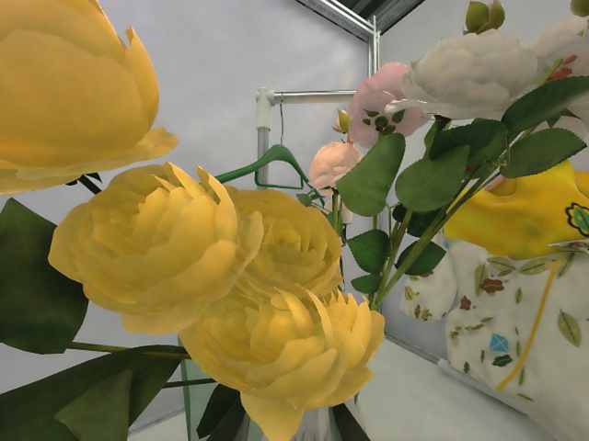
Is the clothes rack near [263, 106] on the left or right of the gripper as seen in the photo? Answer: left
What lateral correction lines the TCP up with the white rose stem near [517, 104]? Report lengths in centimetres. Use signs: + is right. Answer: 11
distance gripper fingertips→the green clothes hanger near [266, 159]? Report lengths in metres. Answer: 0.26
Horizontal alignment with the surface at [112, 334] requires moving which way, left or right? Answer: left
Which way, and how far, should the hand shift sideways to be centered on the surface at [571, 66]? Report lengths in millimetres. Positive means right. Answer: 156
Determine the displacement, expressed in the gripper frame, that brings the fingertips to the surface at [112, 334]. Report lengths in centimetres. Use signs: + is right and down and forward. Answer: -32, 14, 28
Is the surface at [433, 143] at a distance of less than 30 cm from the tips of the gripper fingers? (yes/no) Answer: yes
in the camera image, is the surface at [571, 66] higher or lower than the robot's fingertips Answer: higher
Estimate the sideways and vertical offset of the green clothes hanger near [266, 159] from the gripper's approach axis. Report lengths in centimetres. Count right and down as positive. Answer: -4, -15
